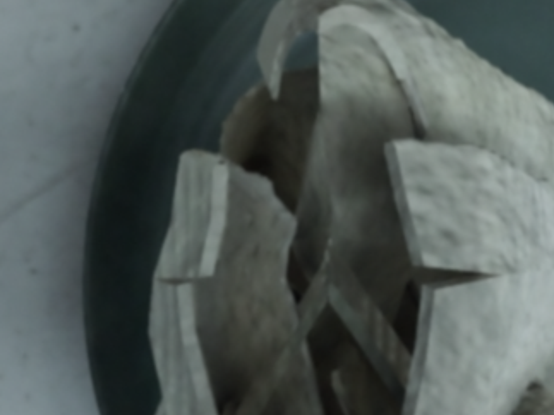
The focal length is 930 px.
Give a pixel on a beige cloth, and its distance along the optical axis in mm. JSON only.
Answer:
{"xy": [374, 216], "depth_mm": 117}

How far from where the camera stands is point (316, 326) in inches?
4.82

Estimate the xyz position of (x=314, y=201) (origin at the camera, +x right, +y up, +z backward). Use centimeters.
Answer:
(0.5, 0.1, -12.0)

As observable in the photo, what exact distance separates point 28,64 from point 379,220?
0.186 m

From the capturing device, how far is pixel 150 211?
0.841ft

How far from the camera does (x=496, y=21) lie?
267mm

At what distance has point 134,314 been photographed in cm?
25.4

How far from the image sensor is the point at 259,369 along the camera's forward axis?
12.3cm

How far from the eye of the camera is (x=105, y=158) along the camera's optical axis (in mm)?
236

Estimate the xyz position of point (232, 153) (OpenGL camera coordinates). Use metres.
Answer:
(-0.007, 0.008, -0.140)

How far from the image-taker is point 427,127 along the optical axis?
12.0 centimetres

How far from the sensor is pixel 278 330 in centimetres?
11.8
